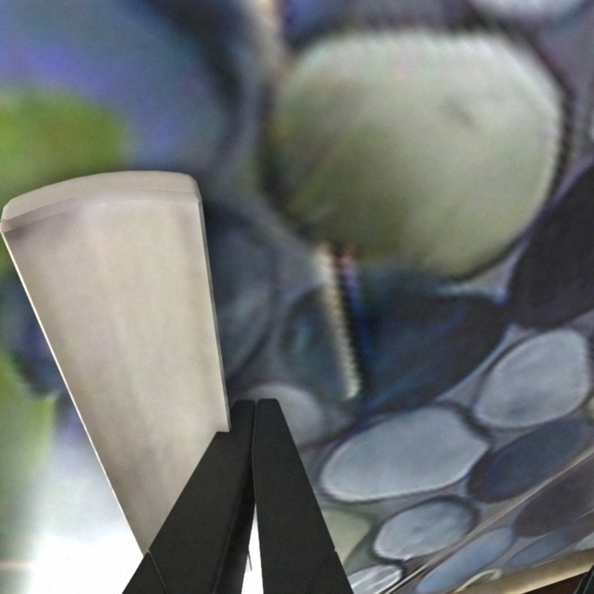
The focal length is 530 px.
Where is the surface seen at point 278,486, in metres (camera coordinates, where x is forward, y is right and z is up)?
(0.085, -0.003, -0.030)

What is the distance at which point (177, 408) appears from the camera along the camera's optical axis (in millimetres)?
92

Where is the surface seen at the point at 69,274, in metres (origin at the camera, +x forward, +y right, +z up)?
(0.069, -0.029, 0.003)

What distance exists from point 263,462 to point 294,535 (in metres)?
0.015

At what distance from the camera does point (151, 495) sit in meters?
0.105

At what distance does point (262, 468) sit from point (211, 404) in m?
0.014

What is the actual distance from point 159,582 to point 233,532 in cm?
1.4

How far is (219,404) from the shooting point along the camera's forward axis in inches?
3.56

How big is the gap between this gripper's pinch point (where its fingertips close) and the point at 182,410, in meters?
0.020

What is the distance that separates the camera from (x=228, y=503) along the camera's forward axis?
82 millimetres

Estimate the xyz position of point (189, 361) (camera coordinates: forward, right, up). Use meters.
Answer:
(0.084, -0.017, -0.010)

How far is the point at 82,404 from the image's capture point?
0.081 m

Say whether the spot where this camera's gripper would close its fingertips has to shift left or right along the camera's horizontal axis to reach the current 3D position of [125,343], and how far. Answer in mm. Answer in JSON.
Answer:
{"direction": "left", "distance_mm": 17}

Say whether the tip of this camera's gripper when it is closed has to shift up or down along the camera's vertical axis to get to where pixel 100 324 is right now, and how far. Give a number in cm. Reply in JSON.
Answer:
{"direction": "up", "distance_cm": 2.0}

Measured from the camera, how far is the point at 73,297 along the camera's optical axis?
7.1cm

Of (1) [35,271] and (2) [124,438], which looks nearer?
(1) [35,271]

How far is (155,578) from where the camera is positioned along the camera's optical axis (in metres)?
0.072

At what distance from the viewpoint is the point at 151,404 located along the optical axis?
90 mm

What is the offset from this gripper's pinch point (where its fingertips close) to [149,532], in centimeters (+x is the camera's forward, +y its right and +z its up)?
(0.3, -2.3, -2.5)

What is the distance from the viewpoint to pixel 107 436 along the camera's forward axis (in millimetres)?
88

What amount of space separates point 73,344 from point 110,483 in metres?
0.034

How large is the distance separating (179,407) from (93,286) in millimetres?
30

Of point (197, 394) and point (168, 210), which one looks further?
point (197, 394)
